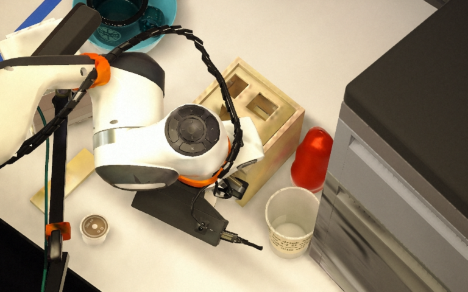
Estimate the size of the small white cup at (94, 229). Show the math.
Real size ≈ 5.3 cm
Edges: (94, 213), (94, 245)
Size in the image = 245 - 213 = 32 px
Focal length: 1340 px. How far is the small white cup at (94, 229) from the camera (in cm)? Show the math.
Depth = focal length · real size / size in the image = 1340 · 5.3 / 32 = 221.9 cm
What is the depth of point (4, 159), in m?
1.619
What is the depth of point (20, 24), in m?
2.301
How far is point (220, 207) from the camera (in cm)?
216.1
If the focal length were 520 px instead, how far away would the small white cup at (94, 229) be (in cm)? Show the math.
Depth = focal length · real size / size in the image = 520 · 5.3 / 32 = 86.1 cm
